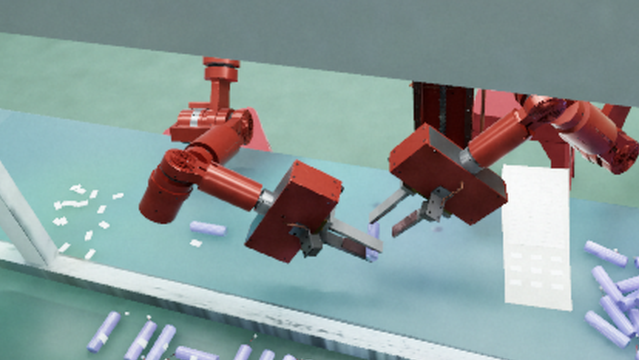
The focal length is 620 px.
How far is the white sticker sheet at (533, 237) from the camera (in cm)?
103.3
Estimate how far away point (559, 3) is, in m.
0.544
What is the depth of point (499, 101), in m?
1.775
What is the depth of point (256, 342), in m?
0.969
